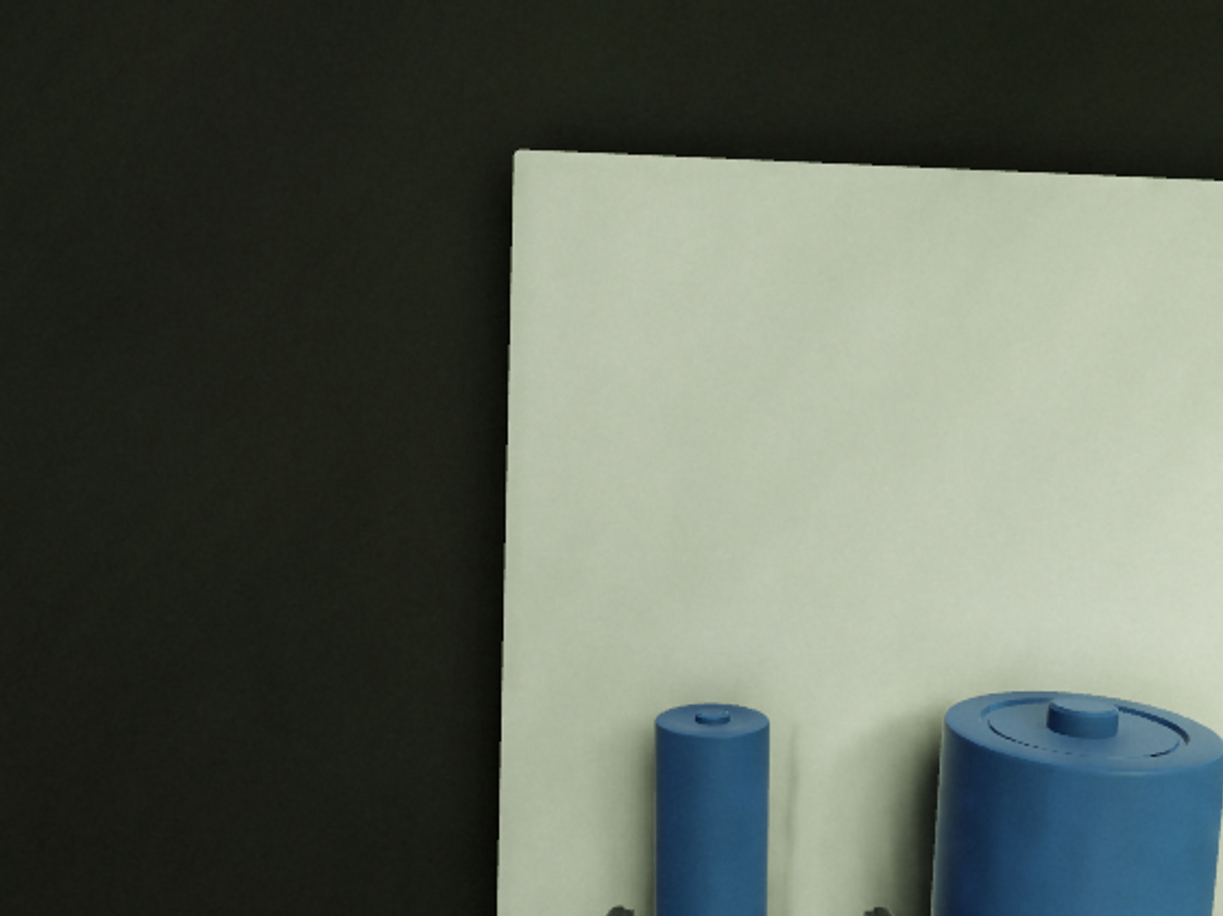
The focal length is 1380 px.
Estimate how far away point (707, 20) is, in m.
0.177
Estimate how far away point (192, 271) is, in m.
0.181
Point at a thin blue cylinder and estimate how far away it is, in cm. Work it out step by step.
Position in the image: (716, 890)
Opposite edges: (654, 874), (766, 874)
Apparent size = 766 - 654 = 112 px
Actual size: about 1.4 cm
Distance = focal length * actual size / apparent size = 1380 * 1.4 / 112 = 17.2 cm
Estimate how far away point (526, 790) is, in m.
0.184
